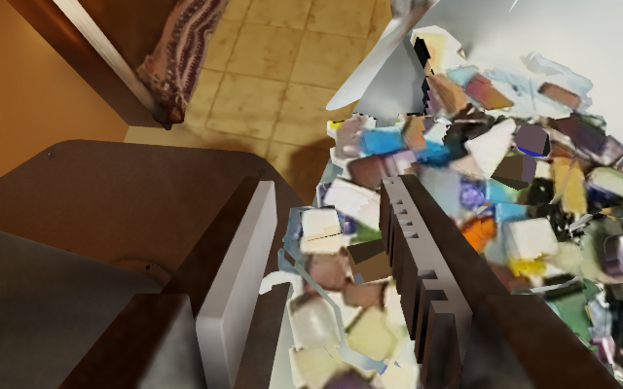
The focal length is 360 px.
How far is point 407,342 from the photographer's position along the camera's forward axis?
3.92 inches

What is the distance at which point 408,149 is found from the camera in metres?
0.122

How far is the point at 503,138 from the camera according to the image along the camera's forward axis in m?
0.121

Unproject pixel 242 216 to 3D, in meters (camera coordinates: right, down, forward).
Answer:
(-0.012, 0.004, 0.063)

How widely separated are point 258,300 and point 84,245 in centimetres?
27.7

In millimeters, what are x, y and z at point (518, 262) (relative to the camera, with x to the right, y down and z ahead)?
(60, 20, 106)

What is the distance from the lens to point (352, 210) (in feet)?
0.379

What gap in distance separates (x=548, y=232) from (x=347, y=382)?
0.072 m

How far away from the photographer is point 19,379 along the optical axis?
245 mm

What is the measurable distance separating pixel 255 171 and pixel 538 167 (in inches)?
18.82

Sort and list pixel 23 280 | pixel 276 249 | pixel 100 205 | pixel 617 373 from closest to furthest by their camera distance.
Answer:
pixel 617 373 < pixel 23 280 < pixel 276 249 < pixel 100 205

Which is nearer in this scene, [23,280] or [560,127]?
[560,127]

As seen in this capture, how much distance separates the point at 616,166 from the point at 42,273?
0.348m

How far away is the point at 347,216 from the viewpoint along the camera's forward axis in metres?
0.115

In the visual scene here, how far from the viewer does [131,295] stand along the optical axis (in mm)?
393

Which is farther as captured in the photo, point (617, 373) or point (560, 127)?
point (560, 127)

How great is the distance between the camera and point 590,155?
0.120 metres
